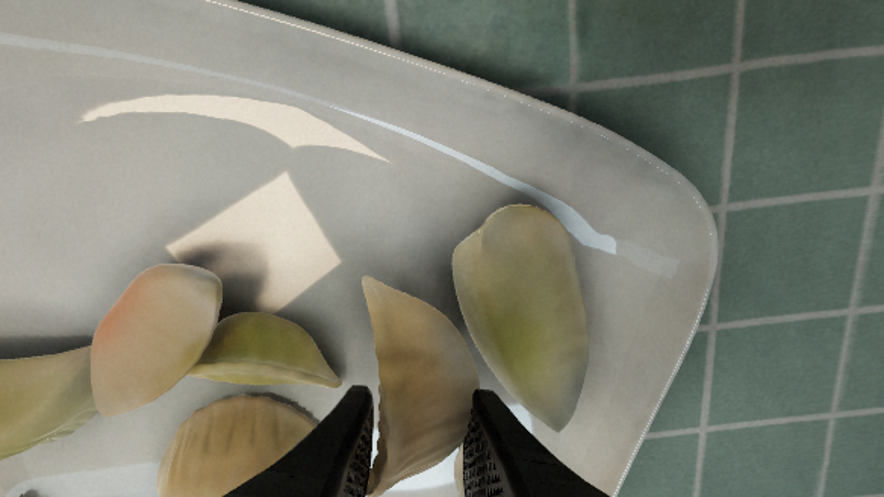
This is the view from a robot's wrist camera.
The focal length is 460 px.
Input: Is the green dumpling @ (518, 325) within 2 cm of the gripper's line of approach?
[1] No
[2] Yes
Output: [1] No
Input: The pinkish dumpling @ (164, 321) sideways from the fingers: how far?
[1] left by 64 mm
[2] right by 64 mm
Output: [1] left by 64 mm
